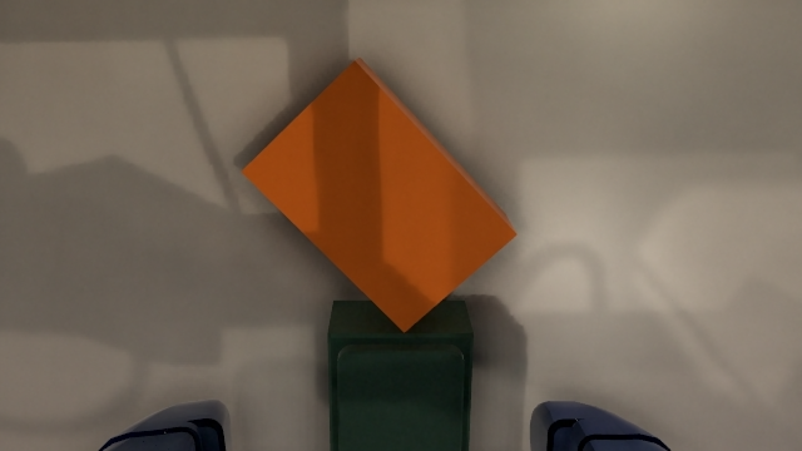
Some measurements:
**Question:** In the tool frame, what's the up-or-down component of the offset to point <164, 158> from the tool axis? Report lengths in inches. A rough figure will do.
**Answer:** 1 inch up

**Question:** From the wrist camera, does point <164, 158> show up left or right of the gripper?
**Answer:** left

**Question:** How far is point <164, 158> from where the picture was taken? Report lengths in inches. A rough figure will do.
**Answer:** 3 inches

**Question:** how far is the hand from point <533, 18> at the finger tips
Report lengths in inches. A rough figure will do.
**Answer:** 2 inches

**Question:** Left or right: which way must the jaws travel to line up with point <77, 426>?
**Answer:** left

